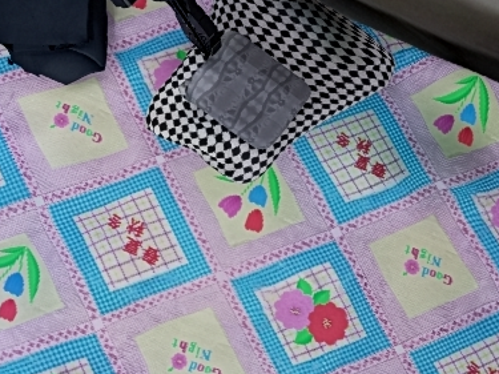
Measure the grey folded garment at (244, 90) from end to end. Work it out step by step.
Real size ≈ 18.2 cm
Endpoints: (206, 61), (289, 123)
Size in the image = √((289 - 206)² + (123 - 61)²) = 104 px
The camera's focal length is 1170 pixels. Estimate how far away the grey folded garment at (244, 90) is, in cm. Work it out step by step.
Depth = focal length × real size / size in the image = 1170 × 18.2 / 104 = 204.8 cm
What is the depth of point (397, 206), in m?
2.207
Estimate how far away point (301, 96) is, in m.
2.053
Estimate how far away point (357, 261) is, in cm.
215.6
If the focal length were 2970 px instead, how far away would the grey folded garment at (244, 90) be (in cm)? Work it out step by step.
Depth = focal length × real size / size in the image = 2970 × 18.2 / 104 = 519.8 cm
